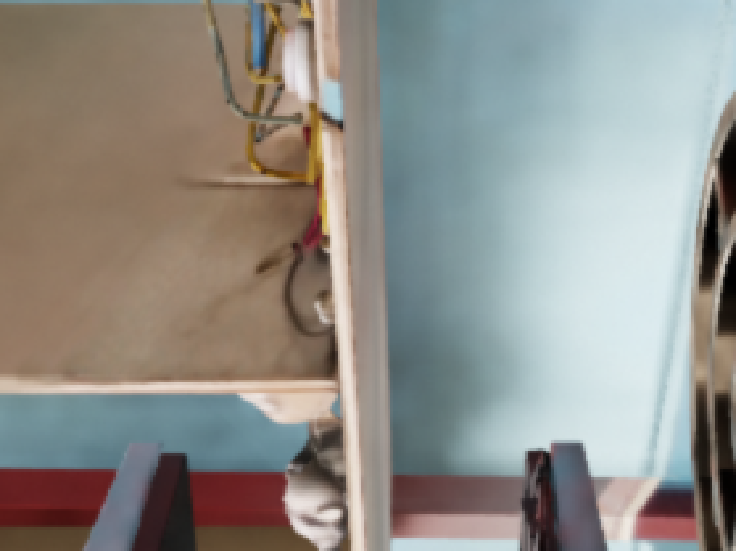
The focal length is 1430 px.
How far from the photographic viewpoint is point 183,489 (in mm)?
169

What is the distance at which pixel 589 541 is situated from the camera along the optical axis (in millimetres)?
153

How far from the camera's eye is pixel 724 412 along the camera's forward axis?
0.29 metres

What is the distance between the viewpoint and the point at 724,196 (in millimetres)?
281

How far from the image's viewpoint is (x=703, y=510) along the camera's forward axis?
0.31m

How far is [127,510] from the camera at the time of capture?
0.526 ft

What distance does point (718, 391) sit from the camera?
0.29 meters

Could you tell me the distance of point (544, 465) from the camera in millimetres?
165
